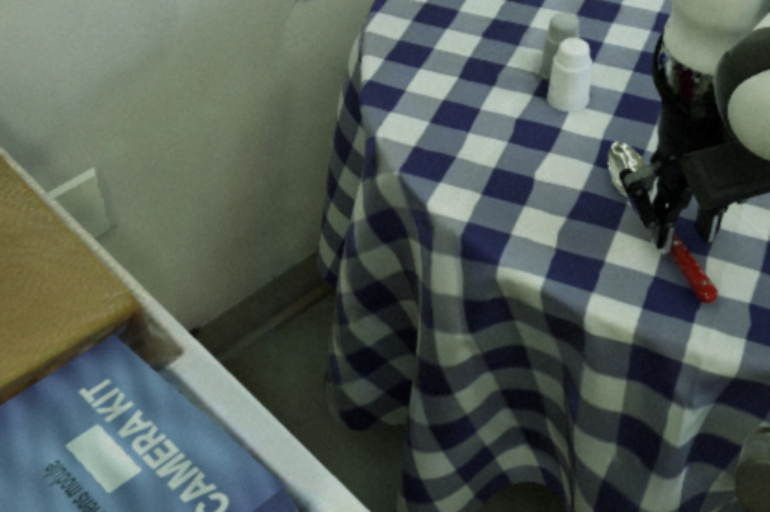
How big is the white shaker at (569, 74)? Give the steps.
Real size ≈ 7.9 cm
Endpoints: (566, 111), (573, 37)
Size in pixels = sqrt((573 - 566)^2 + (111 - 37)^2) = 74 px
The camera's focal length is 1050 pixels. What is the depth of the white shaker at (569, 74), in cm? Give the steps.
Depth = focal length * real size / size in pixels = 1050 * 7.9 / 74 = 112.1 cm
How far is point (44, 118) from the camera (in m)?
1.296
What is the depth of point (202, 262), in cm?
164.7
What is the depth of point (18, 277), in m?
0.856
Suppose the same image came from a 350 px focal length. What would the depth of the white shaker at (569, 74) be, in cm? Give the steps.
Depth = focal length * real size / size in pixels = 350 * 7.9 / 74 = 37.4 cm
